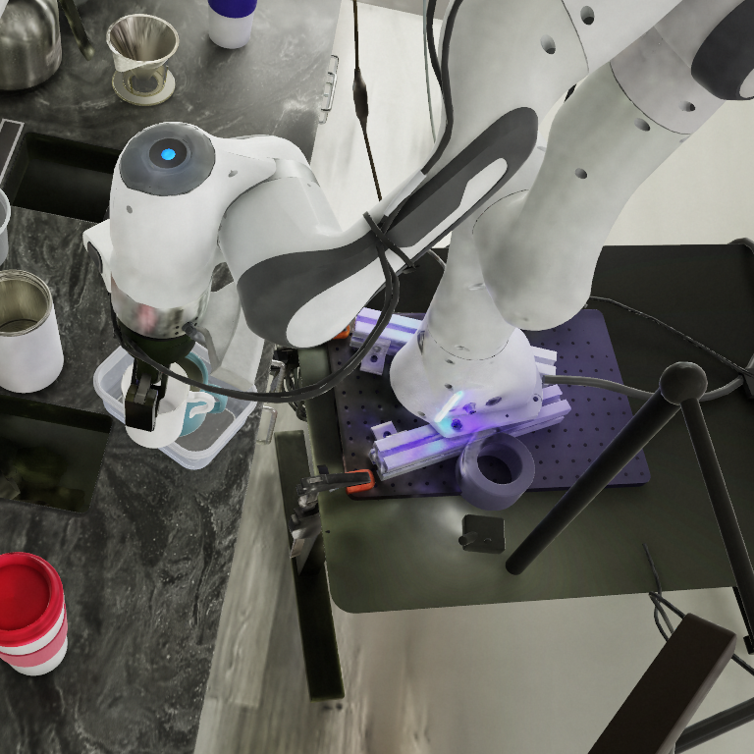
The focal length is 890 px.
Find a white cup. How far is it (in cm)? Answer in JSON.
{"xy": [236, 8], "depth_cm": 137.7}
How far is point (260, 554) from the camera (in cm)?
199.3
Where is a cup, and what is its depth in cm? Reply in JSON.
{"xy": [28, 658], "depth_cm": 88.1}
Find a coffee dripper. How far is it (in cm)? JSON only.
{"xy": [154, 81], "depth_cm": 135.3}
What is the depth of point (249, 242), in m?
0.688
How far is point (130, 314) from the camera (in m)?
0.768
